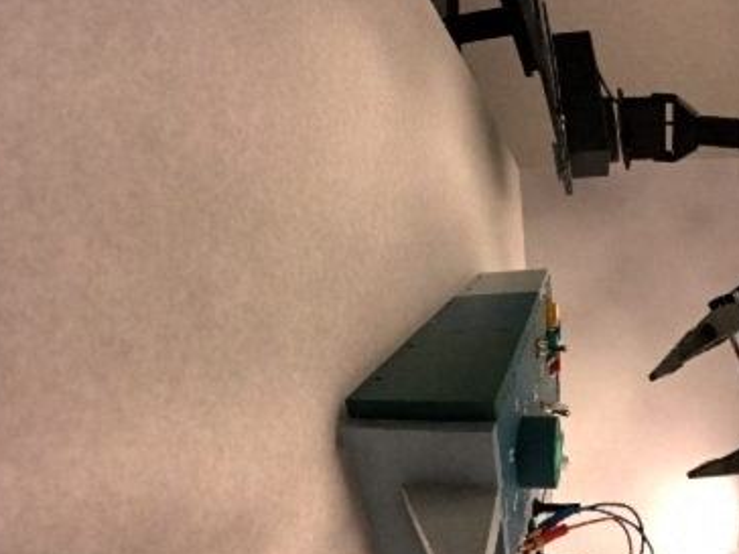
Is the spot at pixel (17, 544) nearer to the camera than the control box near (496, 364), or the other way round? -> spot at pixel (17, 544)
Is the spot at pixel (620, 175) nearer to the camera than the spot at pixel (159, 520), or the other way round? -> spot at pixel (159, 520)
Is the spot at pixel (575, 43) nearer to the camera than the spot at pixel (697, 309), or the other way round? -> spot at pixel (575, 43)
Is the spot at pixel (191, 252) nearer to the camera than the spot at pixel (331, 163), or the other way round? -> spot at pixel (191, 252)
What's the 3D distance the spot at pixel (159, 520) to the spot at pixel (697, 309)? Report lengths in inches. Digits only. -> 34
